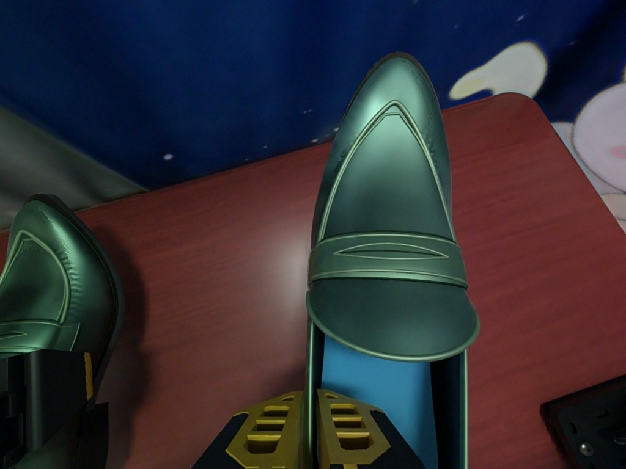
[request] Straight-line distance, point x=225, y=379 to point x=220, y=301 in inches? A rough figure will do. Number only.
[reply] 4
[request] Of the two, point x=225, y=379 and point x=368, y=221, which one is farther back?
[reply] point x=225, y=379
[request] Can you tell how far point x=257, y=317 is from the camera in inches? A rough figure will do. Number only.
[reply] 12
